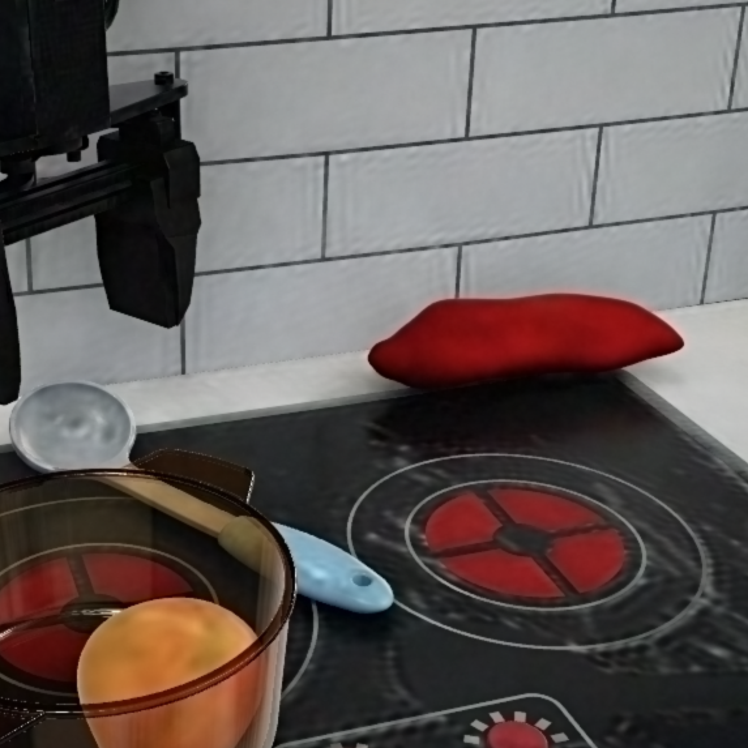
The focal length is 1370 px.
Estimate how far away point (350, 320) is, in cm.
46.9
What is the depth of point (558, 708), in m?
0.296
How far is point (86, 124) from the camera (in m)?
0.341
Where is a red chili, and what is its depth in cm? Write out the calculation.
Pixel: (499, 334)
Edges: (369, 351), (665, 321)
Size in the image = sqrt((665 - 369)^2 + (351 - 321)^2) = 298 px
True size: about 9.7 cm
Depth = focal length * true size / size in the image = 1370 * 9.7 / 298 = 44.6 cm
